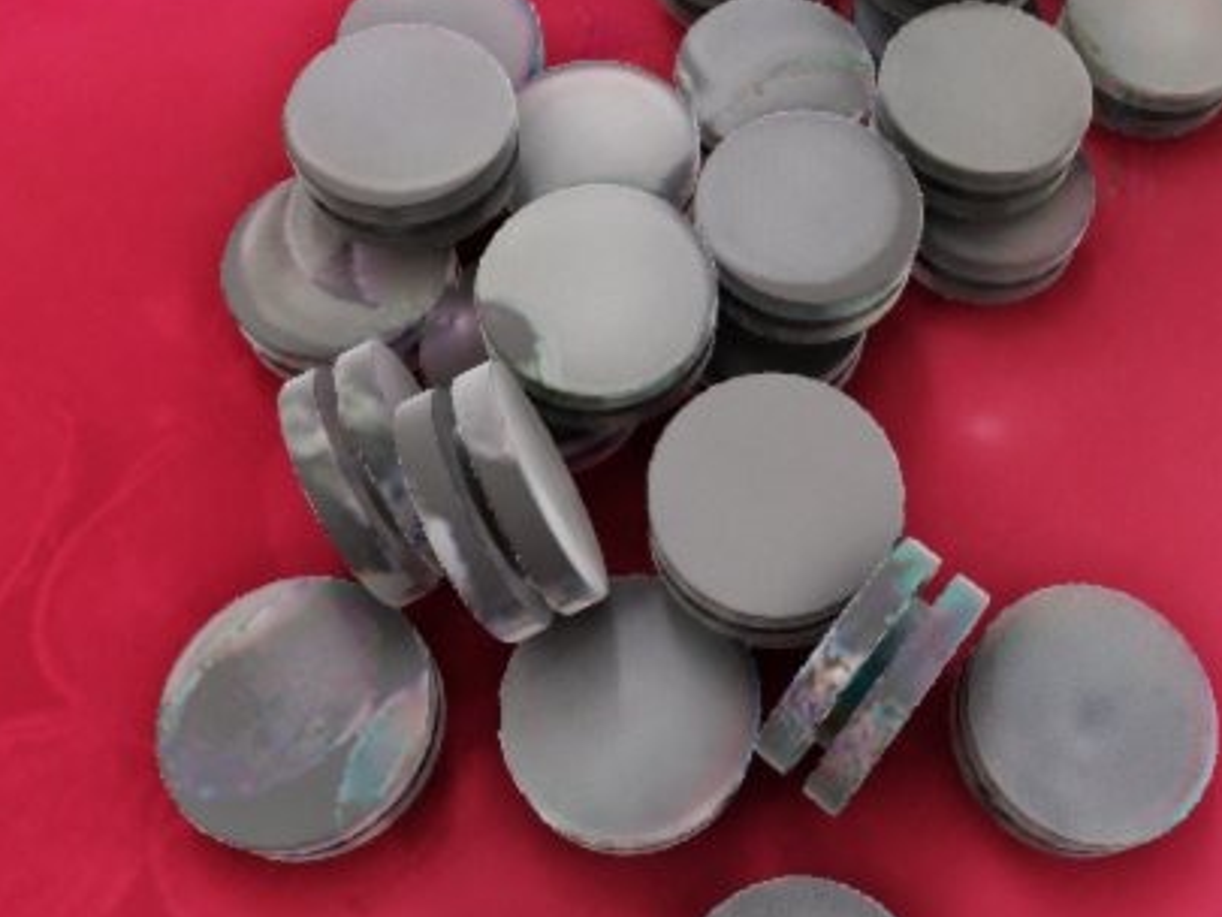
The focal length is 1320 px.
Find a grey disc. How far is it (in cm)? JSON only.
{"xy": [782, 505], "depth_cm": 16.8}
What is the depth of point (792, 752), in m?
0.156
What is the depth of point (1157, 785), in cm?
16.7
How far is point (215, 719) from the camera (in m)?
0.163
